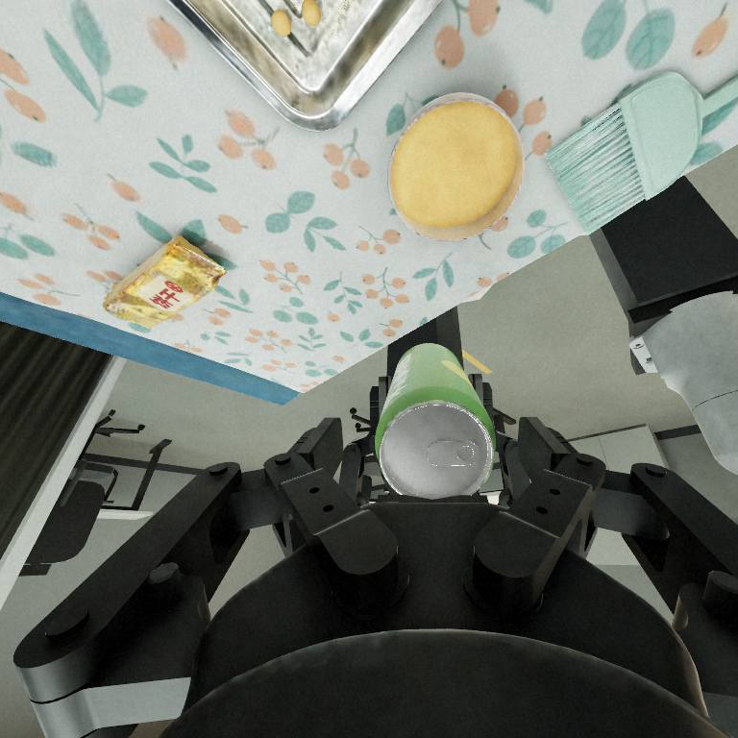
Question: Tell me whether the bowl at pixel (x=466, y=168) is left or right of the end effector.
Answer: right

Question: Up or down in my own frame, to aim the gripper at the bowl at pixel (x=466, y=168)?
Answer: up

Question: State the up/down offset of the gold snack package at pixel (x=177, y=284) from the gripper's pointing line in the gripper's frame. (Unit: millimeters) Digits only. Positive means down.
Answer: -79

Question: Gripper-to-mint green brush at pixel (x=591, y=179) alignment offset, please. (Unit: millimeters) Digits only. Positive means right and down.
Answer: [165, -181]

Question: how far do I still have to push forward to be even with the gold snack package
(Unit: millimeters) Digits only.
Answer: 240

